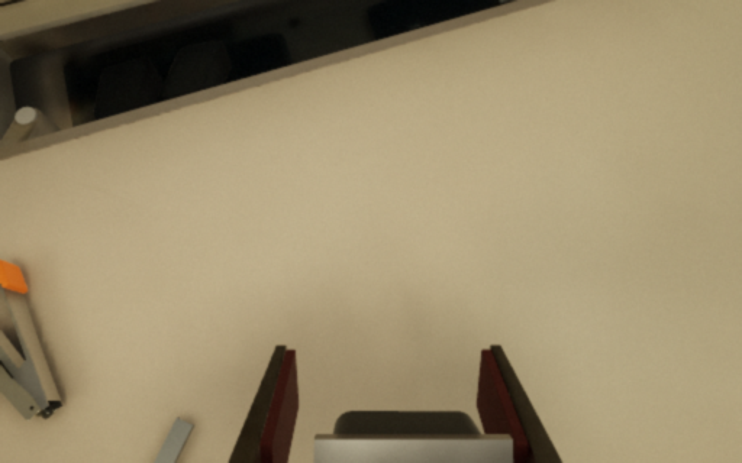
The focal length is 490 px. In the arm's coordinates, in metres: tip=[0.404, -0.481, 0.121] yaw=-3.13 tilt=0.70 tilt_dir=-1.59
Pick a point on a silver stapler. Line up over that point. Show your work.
Silver stapler: at (16, 374)
Where the gripper would land: (376, 386)
Error right in the picture ~ -0.193 m
Error up in the picture ~ 0.006 m
Picture right, in the arm's axes = (cos(yaw), sin(yaw)) = (cos(-3.13), sin(-3.13)) = (-1.000, -0.012)
Picture up, in the arm's axes = (-sin(yaw), cos(yaw)) = (0.012, -1.000)
Move = error right * picture right + error up * picture up = -0.193 * (-1.000, -0.012) + 0.006 * (0.012, -1.000) = (0.193, -0.004) m
Goal = tip + move = (0.404, -0.481) + (0.193, -0.004) = (0.597, -0.485) m
Distance to move = sqrt(0.193**2 + (-0.004)**2) = 0.193 m
Lined up already (within 0.02 m)? 0.193 >= 0.02, so no
